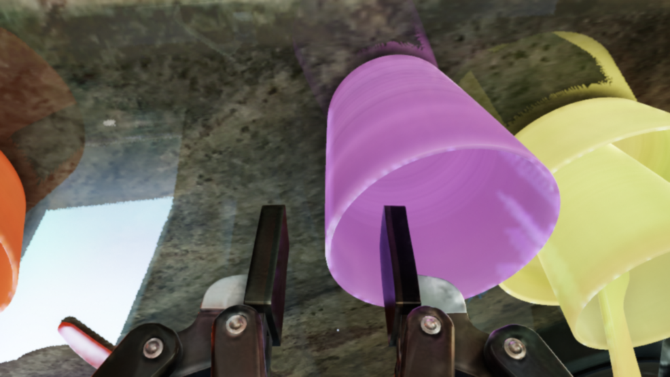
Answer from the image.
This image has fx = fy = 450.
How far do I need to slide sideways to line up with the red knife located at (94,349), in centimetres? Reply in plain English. Probably 15.9 cm left.
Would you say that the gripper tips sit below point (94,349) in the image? No.
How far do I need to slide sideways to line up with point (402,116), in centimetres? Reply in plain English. Probably 2.2 cm right.
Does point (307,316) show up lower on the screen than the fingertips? Yes.
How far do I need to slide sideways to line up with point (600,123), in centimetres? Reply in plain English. Probably 11.3 cm right.
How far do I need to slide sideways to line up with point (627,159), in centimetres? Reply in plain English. Probably 13.7 cm right.
